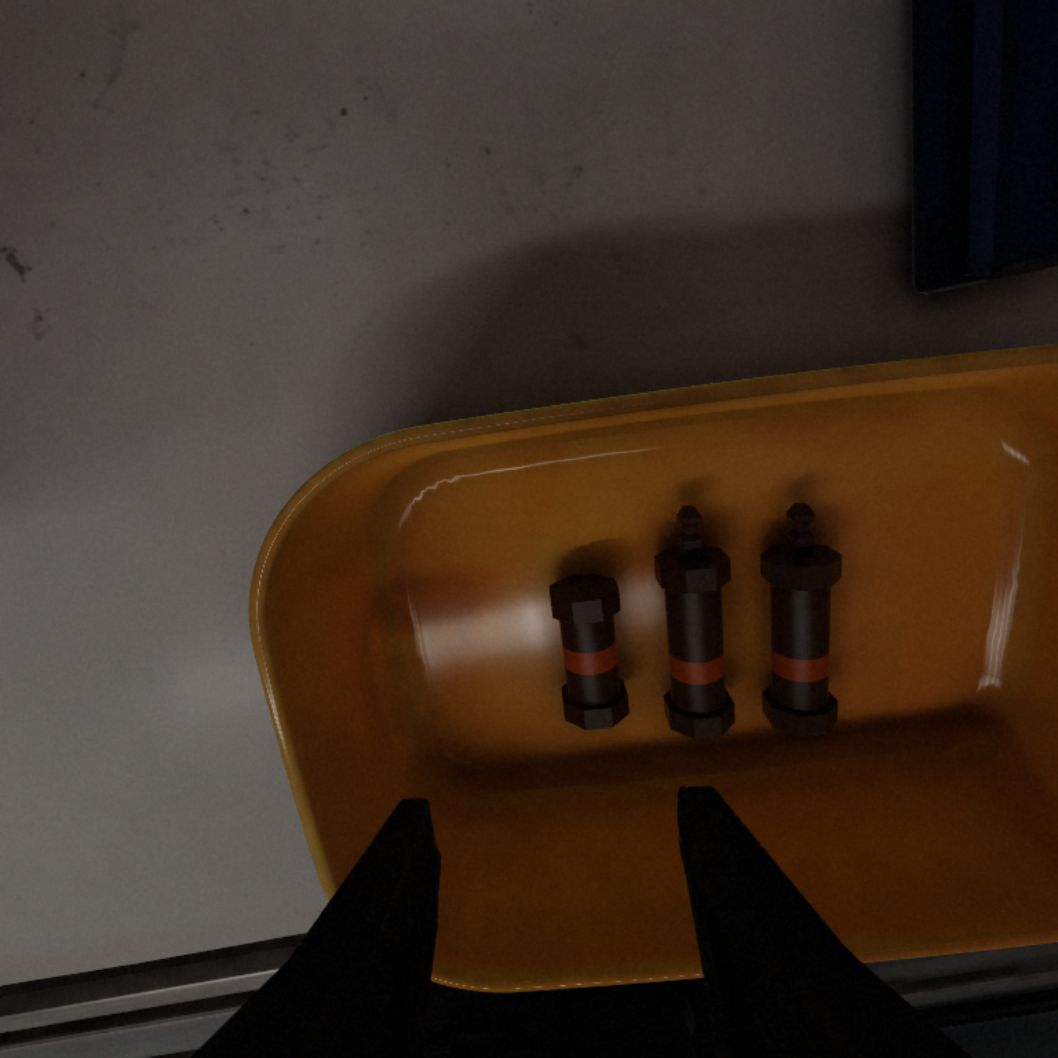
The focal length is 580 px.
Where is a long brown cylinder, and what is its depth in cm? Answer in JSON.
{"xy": [799, 621], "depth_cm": 18.4}
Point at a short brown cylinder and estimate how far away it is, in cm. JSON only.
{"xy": [591, 659], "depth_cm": 18.7}
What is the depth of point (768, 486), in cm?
19.1
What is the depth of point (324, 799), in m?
0.16
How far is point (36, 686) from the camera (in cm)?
21.6
